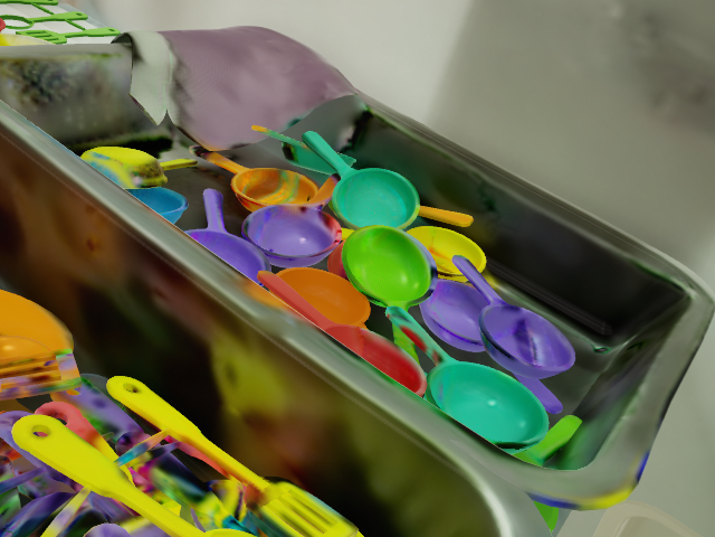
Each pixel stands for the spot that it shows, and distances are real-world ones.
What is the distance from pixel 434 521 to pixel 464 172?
0.245m

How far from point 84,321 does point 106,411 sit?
0.050 m

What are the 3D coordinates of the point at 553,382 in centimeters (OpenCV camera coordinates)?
(8.4, 4.9, 32.4)

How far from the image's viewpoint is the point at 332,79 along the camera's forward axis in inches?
16.75

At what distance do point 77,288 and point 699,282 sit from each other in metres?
0.275

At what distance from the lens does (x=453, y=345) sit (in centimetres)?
31.5

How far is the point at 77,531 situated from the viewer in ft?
0.528

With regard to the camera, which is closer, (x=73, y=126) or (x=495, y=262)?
(x=73, y=126)

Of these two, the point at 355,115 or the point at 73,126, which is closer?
the point at 73,126

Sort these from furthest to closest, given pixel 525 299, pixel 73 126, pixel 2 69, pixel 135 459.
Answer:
pixel 525 299, pixel 73 126, pixel 2 69, pixel 135 459

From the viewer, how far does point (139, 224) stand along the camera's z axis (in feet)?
0.781

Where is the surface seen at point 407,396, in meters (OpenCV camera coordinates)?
(0.014, 0.036, 0.209)

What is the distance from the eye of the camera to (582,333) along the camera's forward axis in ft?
1.212

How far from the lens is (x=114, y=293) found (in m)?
0.234

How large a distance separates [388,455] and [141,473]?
0.063 metres

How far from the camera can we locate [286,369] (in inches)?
8.22

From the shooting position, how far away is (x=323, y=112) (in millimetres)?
437
